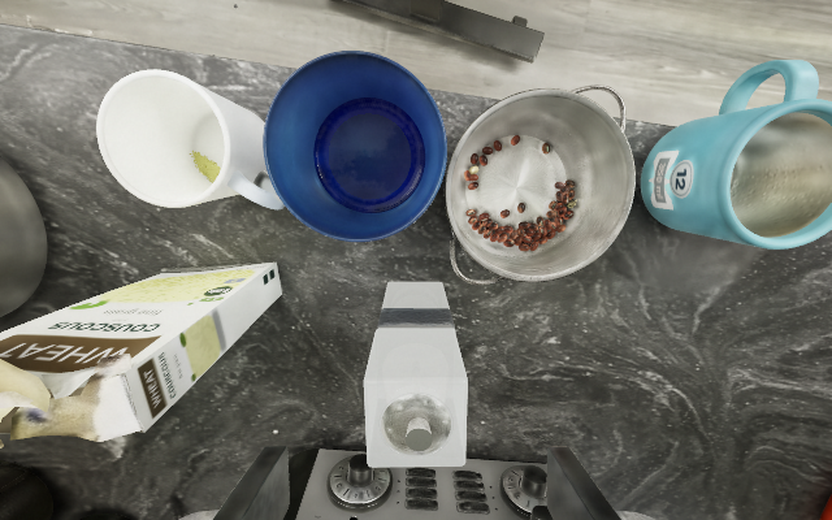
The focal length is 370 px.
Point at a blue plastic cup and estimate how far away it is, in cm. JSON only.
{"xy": [352, 147], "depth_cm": 22.2}
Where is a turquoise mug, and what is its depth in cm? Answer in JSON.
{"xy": [685, 173], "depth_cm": 23.2}
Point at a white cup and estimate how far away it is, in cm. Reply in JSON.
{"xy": [146, 160], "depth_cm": 22.8}
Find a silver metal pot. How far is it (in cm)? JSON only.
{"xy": [592, 141], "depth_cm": 25.7}
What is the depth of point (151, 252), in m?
0.30
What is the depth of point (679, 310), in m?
0.31
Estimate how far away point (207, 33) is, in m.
1.03
